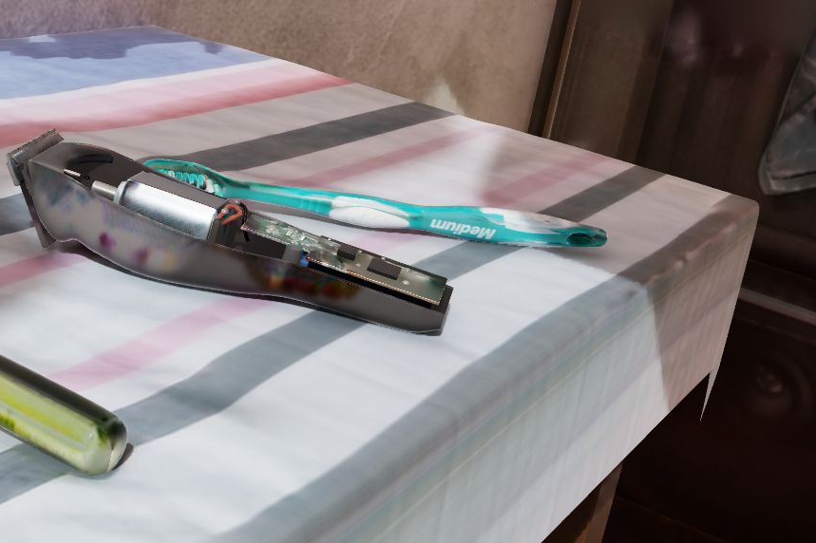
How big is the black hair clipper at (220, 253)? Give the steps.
Real span ≈ 14.1 cm
Edge pixels: (9, 173), (426, 331)
Span in pixels = √((426 - 9)² + (331 - 173)²) = 446 px
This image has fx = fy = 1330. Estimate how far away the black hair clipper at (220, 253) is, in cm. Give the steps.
Distance = focal length × real span / span in pixels = 1330 × 14.1 / 446 = 42.0 cm
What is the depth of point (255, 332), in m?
0.40
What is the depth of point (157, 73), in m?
0.70
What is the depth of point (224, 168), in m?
0.55
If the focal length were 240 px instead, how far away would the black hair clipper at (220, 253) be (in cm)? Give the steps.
Distance = focal length × real span / span in pixels = 240 × 14.1 / 446 = 7.6 cm
